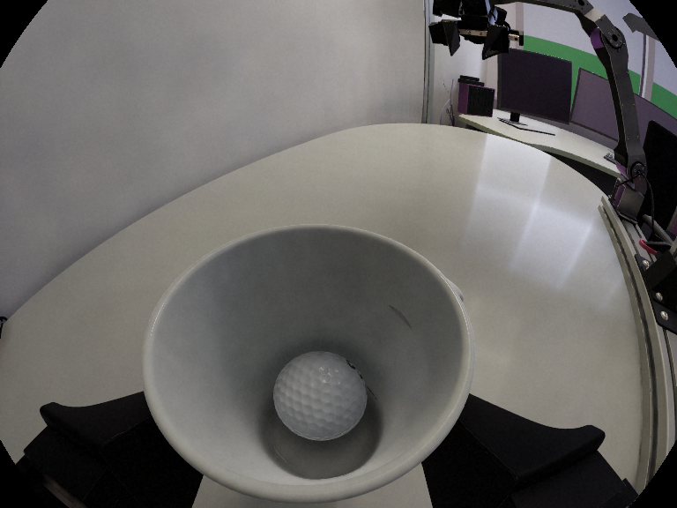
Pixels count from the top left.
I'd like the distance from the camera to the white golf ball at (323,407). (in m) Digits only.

0.091

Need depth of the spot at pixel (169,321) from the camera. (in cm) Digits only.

6.2

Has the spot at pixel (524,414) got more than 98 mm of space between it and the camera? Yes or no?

Yes

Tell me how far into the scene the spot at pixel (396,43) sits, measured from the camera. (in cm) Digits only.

84.5

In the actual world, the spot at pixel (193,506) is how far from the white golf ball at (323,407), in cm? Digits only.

16.7

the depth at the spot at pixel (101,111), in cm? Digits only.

32.3

